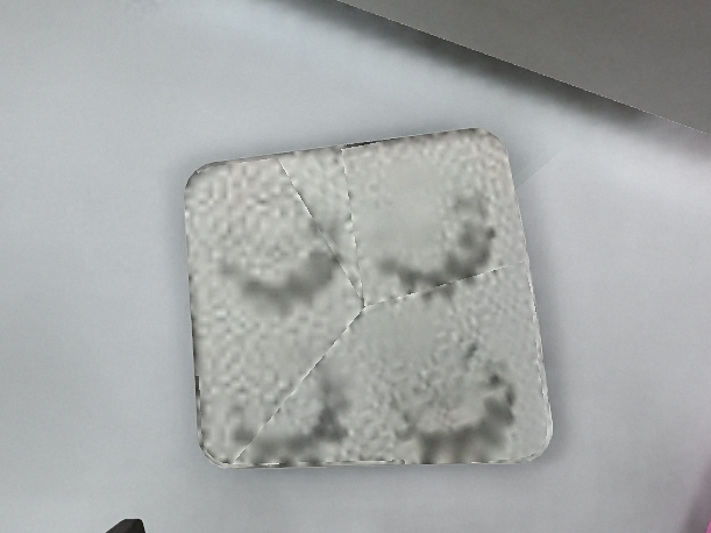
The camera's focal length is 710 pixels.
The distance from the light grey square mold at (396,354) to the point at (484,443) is 0.028 meters.
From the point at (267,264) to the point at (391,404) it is 0.042 meters.
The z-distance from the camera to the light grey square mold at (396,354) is 0.160 meters.
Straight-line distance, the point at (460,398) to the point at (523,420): 0.015 meters.
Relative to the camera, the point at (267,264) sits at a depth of 0.161 meters.
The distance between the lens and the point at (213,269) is 0.161 meters.
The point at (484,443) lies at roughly 0.159 meters from the camera.
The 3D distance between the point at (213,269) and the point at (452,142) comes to 0.062 meters.
